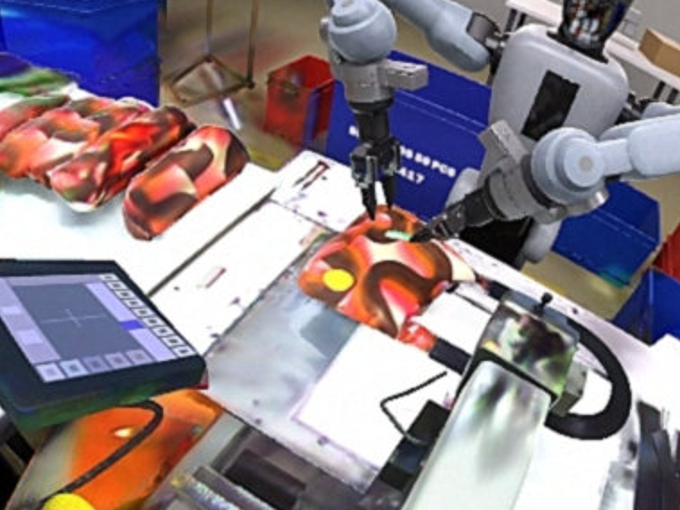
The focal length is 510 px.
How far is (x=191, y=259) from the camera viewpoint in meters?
0.87

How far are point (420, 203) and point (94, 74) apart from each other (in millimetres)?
1561

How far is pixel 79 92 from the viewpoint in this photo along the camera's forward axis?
1230mm

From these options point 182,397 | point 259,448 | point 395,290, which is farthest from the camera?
point 395,290

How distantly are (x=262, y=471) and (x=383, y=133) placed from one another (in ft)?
1.68

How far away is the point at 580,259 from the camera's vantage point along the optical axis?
2455 millimetres

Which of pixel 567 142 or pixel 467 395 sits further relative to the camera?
pixel 567 142

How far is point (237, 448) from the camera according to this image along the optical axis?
0.65 metres

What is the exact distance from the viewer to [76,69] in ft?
5.31

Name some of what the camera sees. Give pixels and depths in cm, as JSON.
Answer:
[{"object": "patterned bag", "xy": [151, 191], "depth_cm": 86.9}]

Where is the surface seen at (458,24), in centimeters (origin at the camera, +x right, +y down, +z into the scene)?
(23.9, -46.7, 93.6)

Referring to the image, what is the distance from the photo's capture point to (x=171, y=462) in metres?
0.65

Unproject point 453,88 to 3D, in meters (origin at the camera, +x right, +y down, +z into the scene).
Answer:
(0.577, -0.853, 2.463)

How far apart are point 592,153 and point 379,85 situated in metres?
0.31

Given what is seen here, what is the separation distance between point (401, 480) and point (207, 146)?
28.93 inches

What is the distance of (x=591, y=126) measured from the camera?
88.5 centimetres

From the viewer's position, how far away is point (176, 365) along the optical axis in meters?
0.52

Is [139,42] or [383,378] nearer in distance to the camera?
[383,378]
